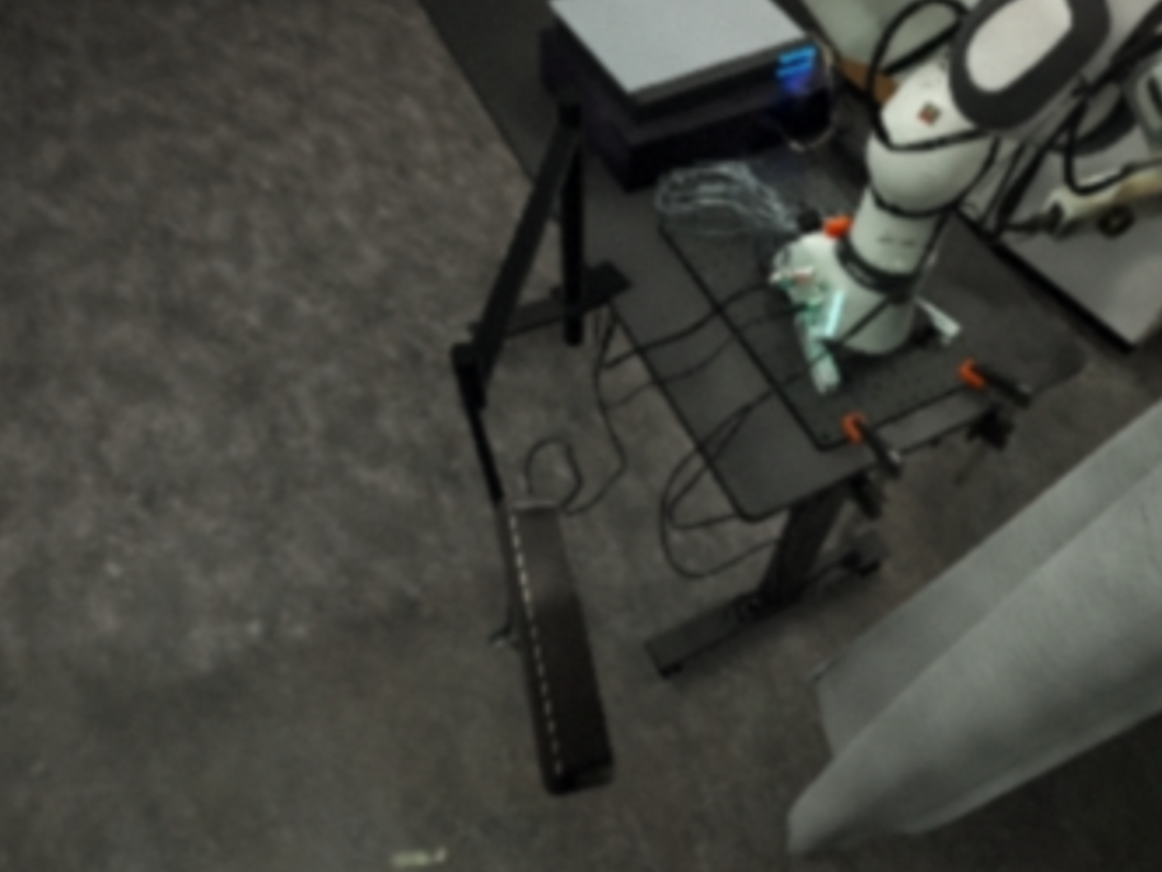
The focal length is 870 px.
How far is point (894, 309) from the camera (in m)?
1.145
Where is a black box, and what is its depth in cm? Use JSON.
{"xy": [649, 152], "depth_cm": 131.2}
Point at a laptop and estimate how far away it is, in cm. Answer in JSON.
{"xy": [708, 8], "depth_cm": 140.2}
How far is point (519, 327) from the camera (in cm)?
220.8
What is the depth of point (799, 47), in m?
1.385
